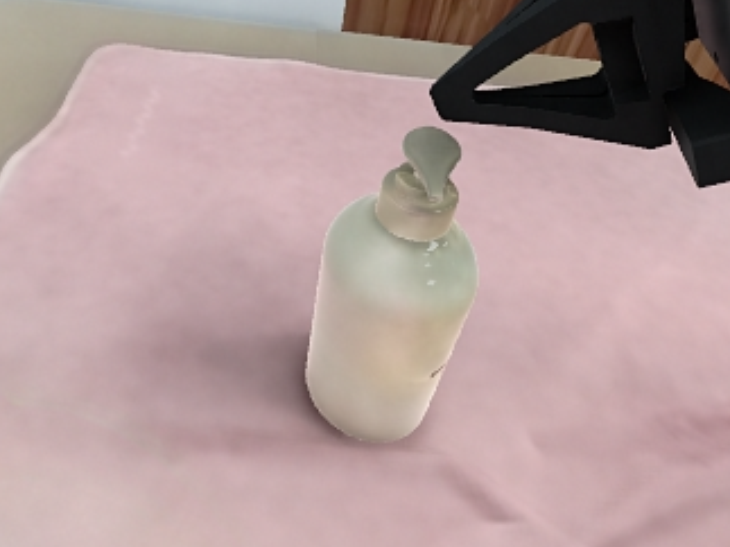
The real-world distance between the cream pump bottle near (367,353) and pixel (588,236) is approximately 28 centimeters.
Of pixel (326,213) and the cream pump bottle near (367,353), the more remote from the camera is pixel (326,213).
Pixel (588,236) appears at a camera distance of 49 centimeters.
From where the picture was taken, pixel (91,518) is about 28 centimeters away.
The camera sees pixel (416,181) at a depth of 25 centimeters.
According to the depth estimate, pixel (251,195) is 46 centimeters from the camera.
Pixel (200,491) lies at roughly 30 centimeters from the camera.
